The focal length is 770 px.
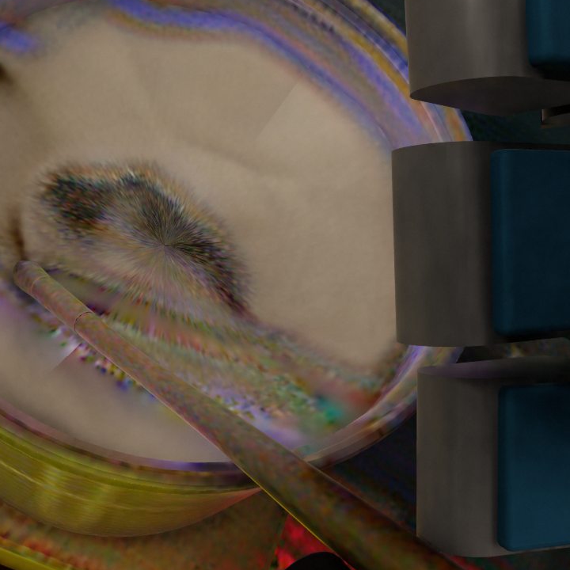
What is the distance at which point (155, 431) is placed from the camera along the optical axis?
15.9cm

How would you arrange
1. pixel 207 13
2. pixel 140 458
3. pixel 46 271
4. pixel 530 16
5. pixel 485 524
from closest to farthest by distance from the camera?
pixel 530 16
pixel 485 524
pixel 140 458
pixel 46 271
pixel 207 13

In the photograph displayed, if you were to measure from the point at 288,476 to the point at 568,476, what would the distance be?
39 millimetres

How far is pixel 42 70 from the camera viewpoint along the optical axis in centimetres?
18.4

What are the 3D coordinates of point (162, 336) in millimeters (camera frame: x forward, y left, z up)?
(177, 28, -12)

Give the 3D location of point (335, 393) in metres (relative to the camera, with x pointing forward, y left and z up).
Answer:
(0.172, -0.011, -0.024)

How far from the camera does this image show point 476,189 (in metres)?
0.09

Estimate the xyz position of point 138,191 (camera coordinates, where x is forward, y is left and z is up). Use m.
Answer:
(0.190, 0.036, 0.023)

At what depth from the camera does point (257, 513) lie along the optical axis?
0.23 meters

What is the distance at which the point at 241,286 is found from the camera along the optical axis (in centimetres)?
19.0

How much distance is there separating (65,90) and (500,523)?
14.2 cm

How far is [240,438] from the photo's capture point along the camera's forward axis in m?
0.12

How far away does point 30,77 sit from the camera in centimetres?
18.2

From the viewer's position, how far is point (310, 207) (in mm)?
199

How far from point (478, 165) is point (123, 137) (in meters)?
0.12

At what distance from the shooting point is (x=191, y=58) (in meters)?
0.20

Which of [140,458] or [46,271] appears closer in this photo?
[140,458]

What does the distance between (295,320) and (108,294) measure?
4.6cm

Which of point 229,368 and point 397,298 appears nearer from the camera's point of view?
point 397,298

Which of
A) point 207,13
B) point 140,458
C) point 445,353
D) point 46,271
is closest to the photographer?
point 140,458

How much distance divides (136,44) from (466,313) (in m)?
0.13

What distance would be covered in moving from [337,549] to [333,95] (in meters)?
0.13

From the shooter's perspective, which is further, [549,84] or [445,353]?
[445,353]
